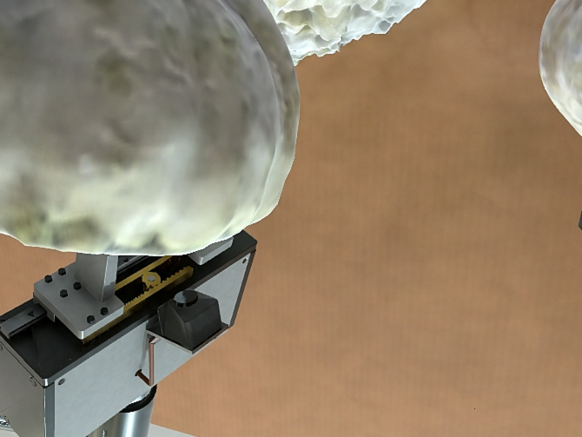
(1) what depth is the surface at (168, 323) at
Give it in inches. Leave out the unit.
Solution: 13.3
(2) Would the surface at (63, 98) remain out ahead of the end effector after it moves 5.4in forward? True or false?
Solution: False
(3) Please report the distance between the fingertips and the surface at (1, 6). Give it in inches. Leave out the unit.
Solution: 3.8
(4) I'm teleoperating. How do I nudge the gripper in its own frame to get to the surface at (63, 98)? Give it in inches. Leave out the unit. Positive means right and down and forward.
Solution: -1.7, 0.4, 2.7
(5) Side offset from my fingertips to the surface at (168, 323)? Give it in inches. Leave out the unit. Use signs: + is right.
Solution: -1.7
